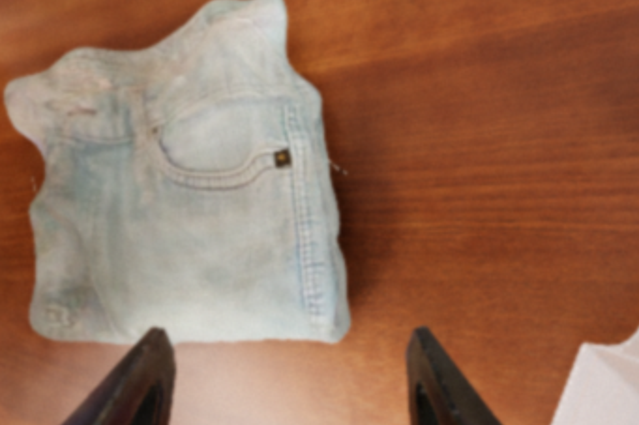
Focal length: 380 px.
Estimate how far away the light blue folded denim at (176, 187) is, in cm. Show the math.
True size ≈ 19.1 cm
Endpoints: (159, 41), (194, 340)
Apparent size = √((194 − 159)² + (340 − 41)²) = 301 px
Distance from the camera = focal length × true size ÷ apparent size = 380 × 19.1 ÷ 301 = 24.1 cm
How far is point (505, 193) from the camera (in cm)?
20.1
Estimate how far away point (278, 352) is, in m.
0.26
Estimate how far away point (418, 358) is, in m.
0.10
